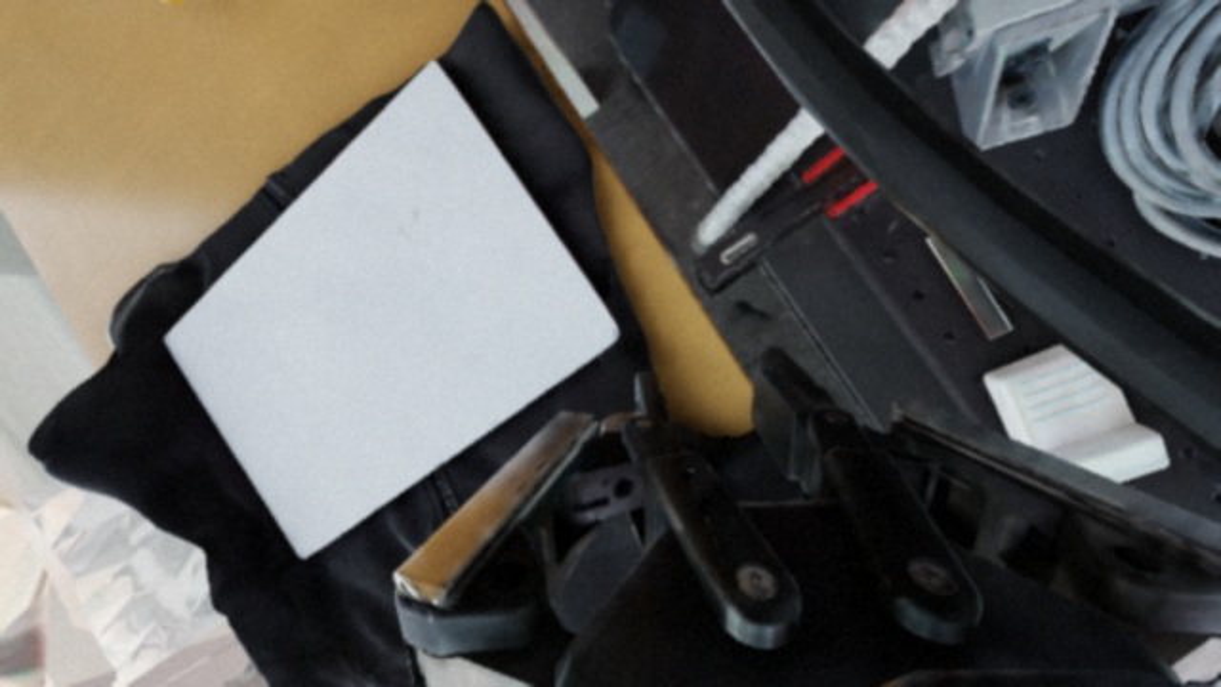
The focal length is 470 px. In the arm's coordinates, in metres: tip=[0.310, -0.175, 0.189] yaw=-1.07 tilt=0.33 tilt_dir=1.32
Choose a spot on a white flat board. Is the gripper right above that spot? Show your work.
White flat board: at (443, 350)
Spot straight below the gripper: (713, 352)
Gap right in the picture ~ -0.166 m
Gap up in the picture ~ 0.003 m
Picture right, in the arm's axes = (cos(yaw), sin(yaw)) = (cos(-1.07), sin(-1.07)) = (0.480, -0.877)
Picture up, in the arm's axes = (-sin(yaw), cos(yaw)) = (0.877, 0.480)
Move = gap right * picture right + gap up * picture up = -0.166 * (0.480, -0.877) + 0.003 * (0.877, 0.480) = (-0.077, 0.147) m
Goal = tip + move = (0.310, -0.175) + (-0.077, 0.147) = (0.233, -0.028) m
Length of the move = sqrt((-0.077)**2 + 0.147**2) = 0.166 m
Lined up (within 0.02 m)? 0.166 >= 0.02, so no
